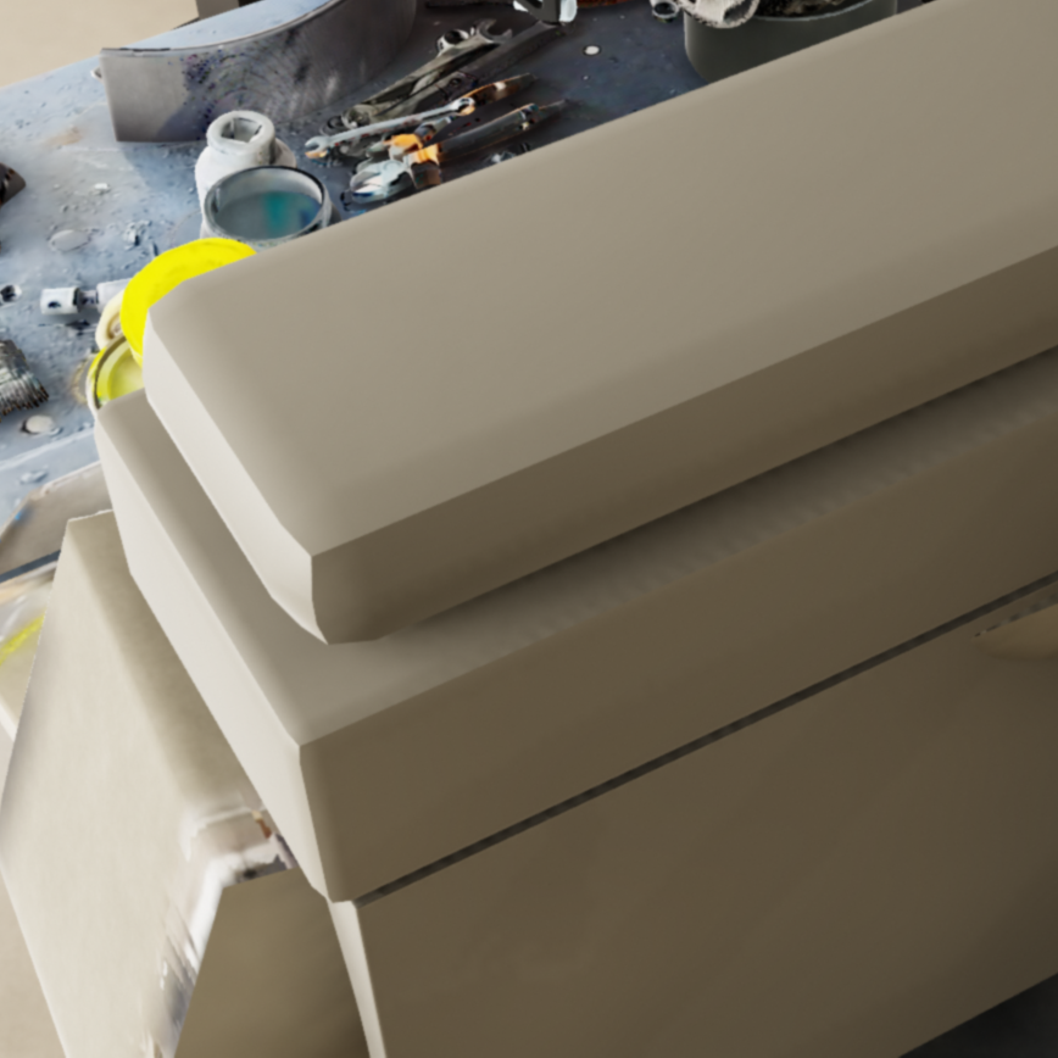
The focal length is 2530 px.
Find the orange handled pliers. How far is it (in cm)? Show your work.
Location: (500, 129)
Edge pixels: (357, 173), (541, 123)
Size in pixels = √((541 − 357)² + (173 − 123)²) = 191 px
True size ≈ 12.9 cm
Depth = focal length × true size ÷ size in pixels = 2530 × 12.9 ÷ 191 = 170.9 cm
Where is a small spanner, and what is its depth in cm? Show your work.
Location: (443, 113)
Edge pixels: (319, 146), (474, 101)
Size in pixels = √((474 − 319)² + (146 − 101)²) = 161 px
True size ≈ 10.6 cm
Depth = focal length × true size ÷ size in pixels = 2530 × 10.6 ÷ 161 = 166.6 cm
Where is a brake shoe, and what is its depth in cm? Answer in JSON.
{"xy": [319, 60], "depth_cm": 168.3}
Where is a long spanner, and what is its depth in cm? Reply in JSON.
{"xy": [544, 34], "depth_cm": 174.5}
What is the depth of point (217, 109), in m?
1.674
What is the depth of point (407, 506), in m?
0.765
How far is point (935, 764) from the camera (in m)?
0.961
